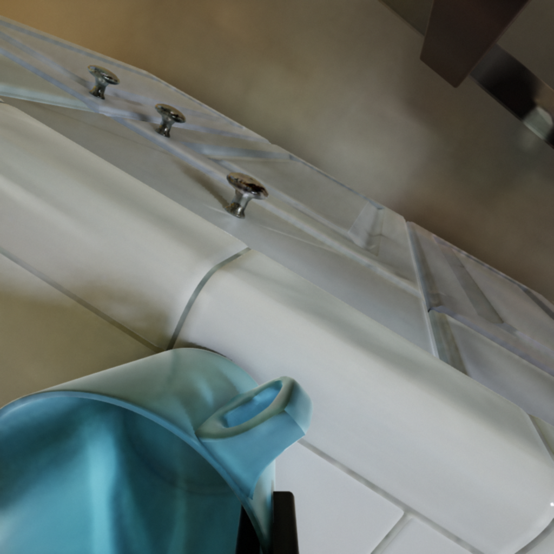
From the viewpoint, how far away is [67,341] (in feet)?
0.642

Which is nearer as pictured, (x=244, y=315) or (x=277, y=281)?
(x=244, y=315)

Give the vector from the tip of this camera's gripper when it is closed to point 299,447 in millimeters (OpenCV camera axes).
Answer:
(12, -5, 44)

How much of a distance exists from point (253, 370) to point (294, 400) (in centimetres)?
7.1

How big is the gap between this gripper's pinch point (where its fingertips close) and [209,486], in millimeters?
58

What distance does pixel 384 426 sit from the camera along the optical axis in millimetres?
165

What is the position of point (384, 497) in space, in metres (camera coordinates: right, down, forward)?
(0.043, 0.088, 0.176)

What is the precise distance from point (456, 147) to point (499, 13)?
1.791ft

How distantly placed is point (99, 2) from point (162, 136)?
36.42 inches

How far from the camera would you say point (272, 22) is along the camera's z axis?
1009 millimetres

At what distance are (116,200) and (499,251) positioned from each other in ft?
3.283

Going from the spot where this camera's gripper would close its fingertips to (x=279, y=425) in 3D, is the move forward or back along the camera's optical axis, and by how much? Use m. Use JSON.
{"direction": "back", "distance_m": 0.035}

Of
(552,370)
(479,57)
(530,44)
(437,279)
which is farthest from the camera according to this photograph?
(530,44)

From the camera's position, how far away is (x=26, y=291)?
195mm

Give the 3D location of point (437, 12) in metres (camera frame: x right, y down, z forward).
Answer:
(0.213, -0.351, 0.584)

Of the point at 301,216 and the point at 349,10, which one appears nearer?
the point at 301,216

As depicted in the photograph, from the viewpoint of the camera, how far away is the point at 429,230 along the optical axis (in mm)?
1032

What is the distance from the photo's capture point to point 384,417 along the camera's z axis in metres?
0.165

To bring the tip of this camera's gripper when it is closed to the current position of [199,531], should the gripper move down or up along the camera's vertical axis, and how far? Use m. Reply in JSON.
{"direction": "down", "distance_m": 0.025}

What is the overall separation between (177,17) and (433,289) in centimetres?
98.0

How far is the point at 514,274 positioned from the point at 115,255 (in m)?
1.033

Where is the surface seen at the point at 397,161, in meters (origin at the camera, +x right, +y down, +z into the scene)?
(0.278, -0.266, 1.014)

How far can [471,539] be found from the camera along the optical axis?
170 mm

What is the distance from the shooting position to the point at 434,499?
169 millimetres

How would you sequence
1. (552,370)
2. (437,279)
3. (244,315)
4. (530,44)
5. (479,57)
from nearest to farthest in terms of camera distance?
1. (244,315)
2. (552,370)
3. (437,279)
4. (479,57)
5. (530,44)

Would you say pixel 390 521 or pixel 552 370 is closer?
pixel 390 521

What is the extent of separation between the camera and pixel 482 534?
6.61 inches
